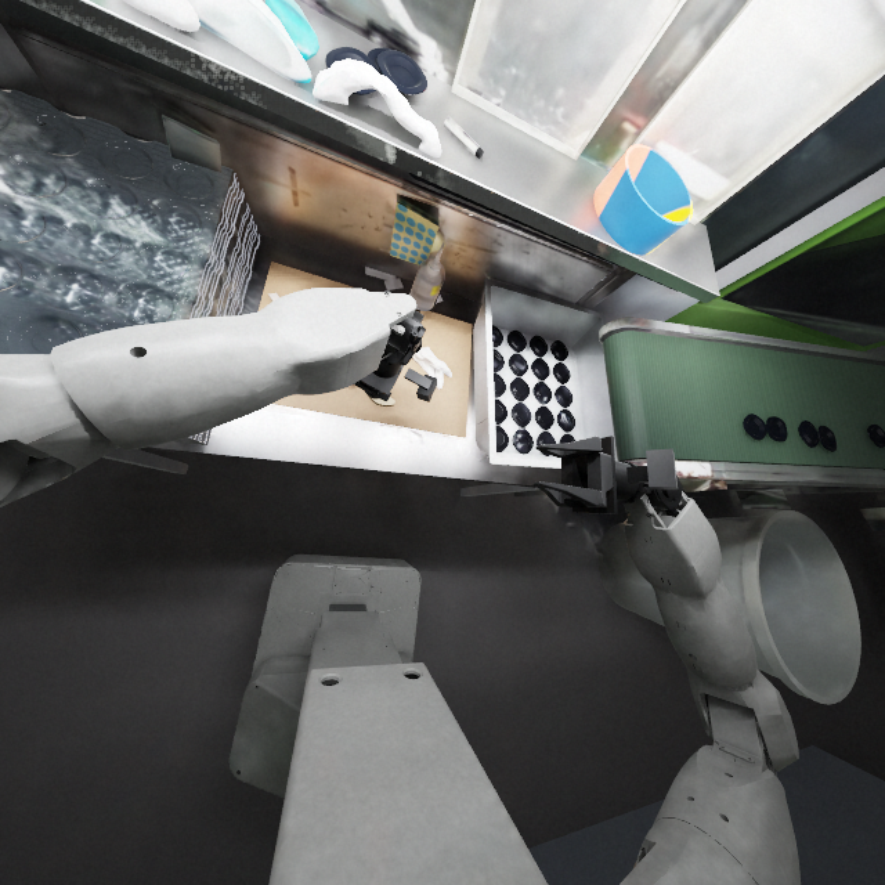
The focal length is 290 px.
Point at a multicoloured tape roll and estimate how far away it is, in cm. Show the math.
Location: (639, 205)
Edge pixels: (611, 170), (674, 233)
Span in pixels = √((674 − 611)² + (233 − 170)²) = 89 px
Physical span ≈ 13.4 cm
Depth = focal length × physical span ÷ span in pixels = 290 × 13.4 ÷ 89 = 43.7 cm
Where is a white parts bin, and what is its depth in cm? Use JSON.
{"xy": [541, 315], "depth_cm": 81.0}
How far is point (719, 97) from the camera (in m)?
0.398
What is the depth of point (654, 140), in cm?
44.6
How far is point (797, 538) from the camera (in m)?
1.269
